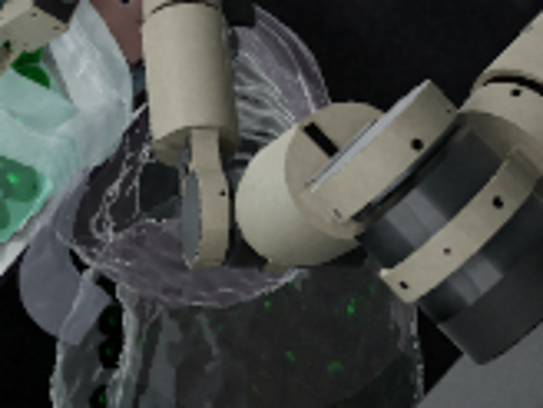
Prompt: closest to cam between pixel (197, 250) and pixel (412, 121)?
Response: pixel (412, 121)

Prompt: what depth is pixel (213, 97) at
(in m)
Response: ~2.0 m

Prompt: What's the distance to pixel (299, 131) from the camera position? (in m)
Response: ~1.8 m

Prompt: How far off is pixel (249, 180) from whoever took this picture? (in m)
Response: ~1.9 m

